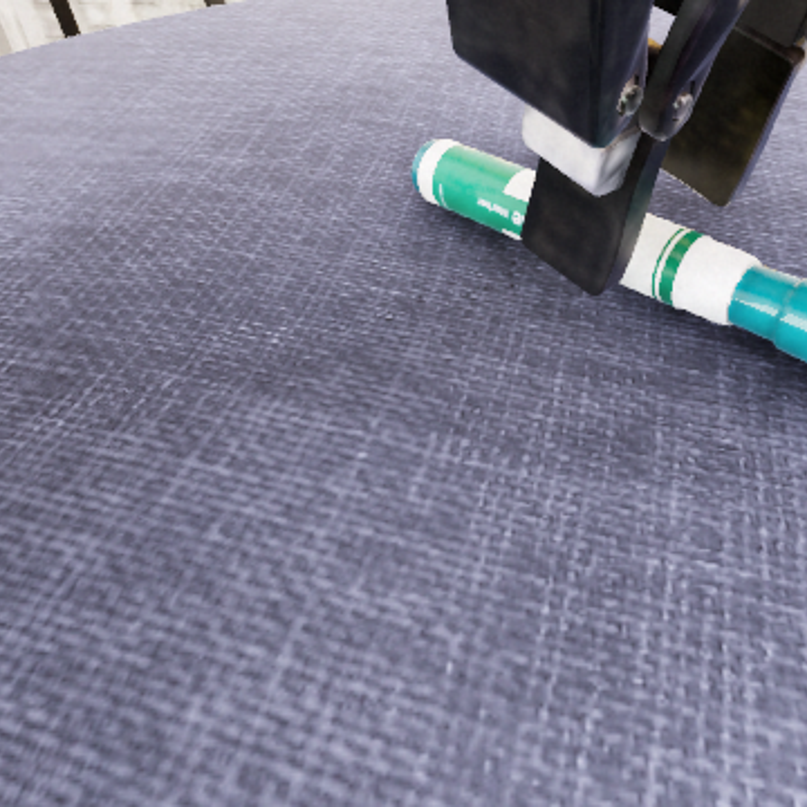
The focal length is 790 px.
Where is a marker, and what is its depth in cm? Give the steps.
Position in the image: (687, 256)
Edges: (675, 306), (703, 235)
Size in the image = √((703 − 675)² + (306 − 235)²) = 76 px
Physical size ≈ 1.7 cm
Depth = focal length × physical size ÷ size in the image = 790 × 1.7 ÷ 76 = 17.7 cm
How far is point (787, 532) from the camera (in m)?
0.136
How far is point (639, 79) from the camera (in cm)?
10.7
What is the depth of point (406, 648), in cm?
12.1
